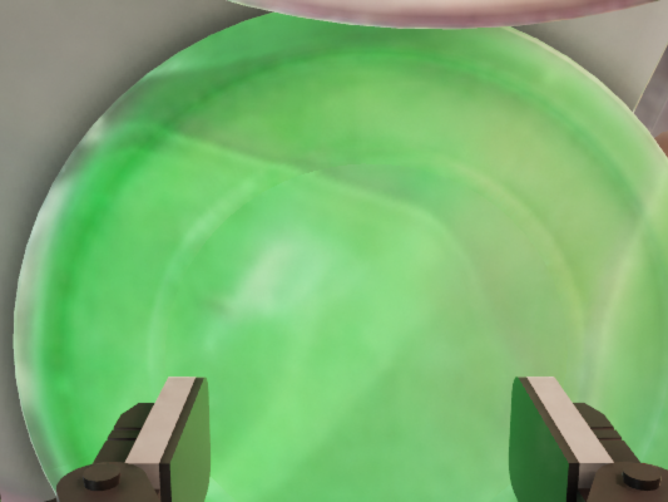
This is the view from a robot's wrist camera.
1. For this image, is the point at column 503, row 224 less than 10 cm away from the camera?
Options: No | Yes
No
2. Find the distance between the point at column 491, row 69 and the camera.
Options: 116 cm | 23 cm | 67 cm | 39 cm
23 cm
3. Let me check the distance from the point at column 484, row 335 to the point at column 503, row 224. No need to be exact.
3 cm
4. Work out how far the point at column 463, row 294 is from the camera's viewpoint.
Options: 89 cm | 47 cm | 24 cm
24 cm
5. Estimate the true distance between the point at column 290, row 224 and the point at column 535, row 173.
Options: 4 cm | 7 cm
7 cm
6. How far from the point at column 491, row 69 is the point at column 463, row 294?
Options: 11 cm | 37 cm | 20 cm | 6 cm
6 cm
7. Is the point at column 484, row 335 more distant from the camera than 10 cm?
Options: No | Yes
Yes
